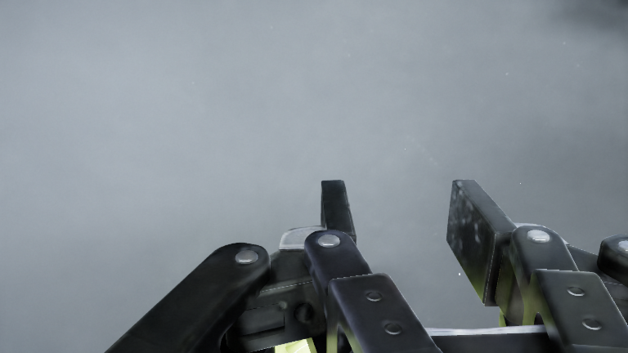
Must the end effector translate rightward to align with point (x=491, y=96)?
Yes
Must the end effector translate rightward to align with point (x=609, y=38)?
Yes
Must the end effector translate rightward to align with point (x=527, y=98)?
Yes
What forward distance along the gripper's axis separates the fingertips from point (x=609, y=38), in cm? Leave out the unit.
17.9
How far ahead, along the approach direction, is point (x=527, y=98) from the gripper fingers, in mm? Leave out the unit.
173
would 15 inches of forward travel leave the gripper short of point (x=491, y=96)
No
